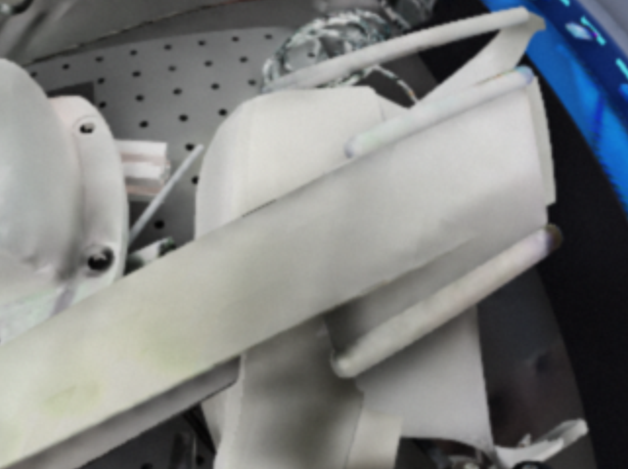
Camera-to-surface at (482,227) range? ~0.155m
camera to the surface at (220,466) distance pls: ~0.113m
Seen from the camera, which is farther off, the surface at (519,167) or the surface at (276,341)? the surface at (519,167)
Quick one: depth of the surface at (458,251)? ~0.149m
